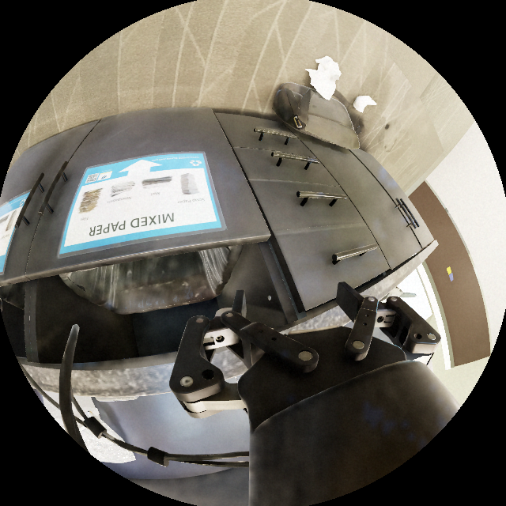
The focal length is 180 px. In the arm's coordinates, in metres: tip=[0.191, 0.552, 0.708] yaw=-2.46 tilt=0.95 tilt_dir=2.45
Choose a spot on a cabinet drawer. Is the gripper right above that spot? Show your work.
Cabinet drawer: at (313, 257)
Where the gripper would land: (199, 89)
Offset right in the image ≈ 0.086 m
Offset up in the image ≈ -0.112 m
Image right, in the arm's axes = (cos(yaw), sin(yaw)) = (cos(-2.46), sin(-2.46)) = (-0.777, -0.630)
Image up, in the arm's axes = (-sin(yaw), cos(yaw)) = (0.630, -0.777)
Move = offset right × image right + offset up × image up = 0.086 × (-0.777, -0.630) + (-0.112) × (0.630, -0.777) = (-0.137, 0.033) m
New position = tip + move = (0.191, 0.552) + (-0.137, 0.033) = (0.054, 0.585) m
Distance to move = √((-0.137)² + 0.033²) = 0.141 m
Lined up (within 0.02 m)? 0.141 ≥ 0.02, so no
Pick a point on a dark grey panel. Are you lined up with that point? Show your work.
Dark grey panel: at (133, 183)
Where the gripper would land: (199, 89)
Offset right in the image ≈ -0.185 m
Offset up in the image ≈ -0.011 m
Image right, in the arm's axes = (cos(yaw), sin(yaw)) = (cos(-2.46), sin(-2.46)) = (-0.777, -0.630)
Image up, in the arm's axes = (-sin(yaw), cos(yaw)) = (0.630, -0.777)
Move = offset right × image right + offset up × image up = -0.185 × (-0.777, -0.630) + (-0.011) × (0.630, -0.777) = (0.137, 0.125) m
New position = tip + move = (0.191, 0.552) + (0.137, 0.125) = (0.328, 0.677) m
Distance to move = √(0.137² + 0.125²) = 0.185 m
Lined up (within 0.02 m)? 0.185 ≥ 0.02, so no
